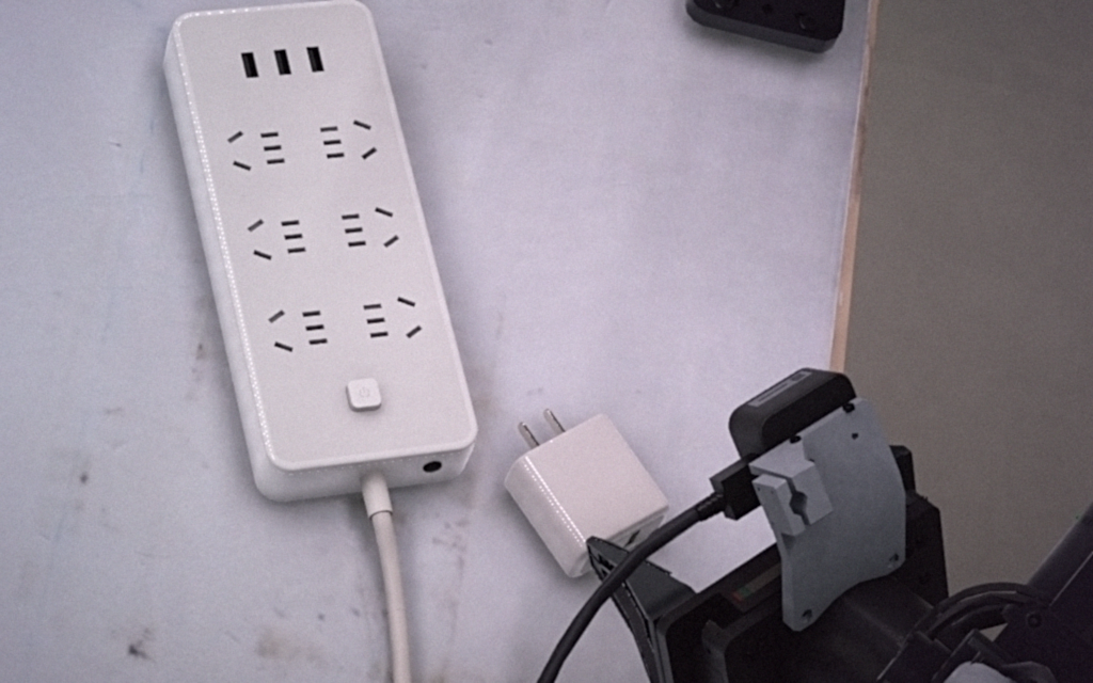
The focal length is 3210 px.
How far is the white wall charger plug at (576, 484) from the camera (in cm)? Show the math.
Real span ~ 4.9 cm
Endpoints: (528, 518), (629, 448)
Span in the image = sqrt((629 - 528)**2 + (518 - 448)**2) = 123 px
Depth = focal length * real span / span in the image = 3210 * 4.9 / 123 = 127.9 cm
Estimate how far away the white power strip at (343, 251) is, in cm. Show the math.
Real span ~ 9.0 cm
Endpoints: (211, 281), (427, 233)
Span in the image = sqrt((427 - 211)**2 + (281 - 233)**2) = 221 px
Depth = focal length * real span / span in the image = 3210 * 9.0 / 221 = 130.7 cm
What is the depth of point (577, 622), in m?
1.095
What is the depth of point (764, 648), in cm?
114.3
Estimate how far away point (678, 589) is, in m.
1.154
